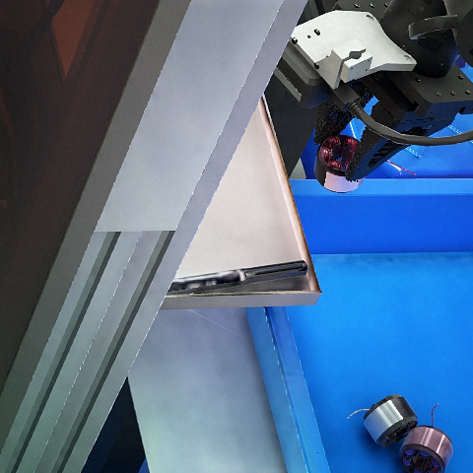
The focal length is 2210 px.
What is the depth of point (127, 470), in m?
2.242
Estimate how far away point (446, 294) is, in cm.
172.2
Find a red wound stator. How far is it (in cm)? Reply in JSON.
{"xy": [435, 457], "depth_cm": 158.5}
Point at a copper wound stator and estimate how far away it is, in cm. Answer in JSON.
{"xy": [396, 411], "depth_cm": 159.5}
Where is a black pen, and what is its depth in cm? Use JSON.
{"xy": [250, 275], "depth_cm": 149.8}
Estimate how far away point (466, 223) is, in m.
1.722
